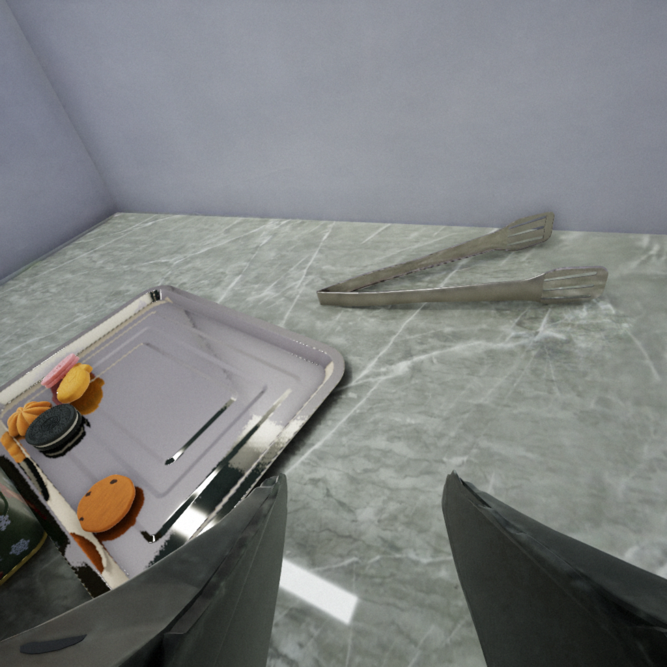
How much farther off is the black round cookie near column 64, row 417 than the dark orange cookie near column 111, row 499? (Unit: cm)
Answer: 7.5 centimeters.
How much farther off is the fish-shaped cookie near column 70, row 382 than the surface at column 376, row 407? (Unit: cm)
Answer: 6.9 centimeters.
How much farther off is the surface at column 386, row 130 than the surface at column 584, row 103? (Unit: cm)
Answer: 10.2 centimeters.
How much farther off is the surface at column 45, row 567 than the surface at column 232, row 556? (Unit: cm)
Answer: 22.1 centimeters.
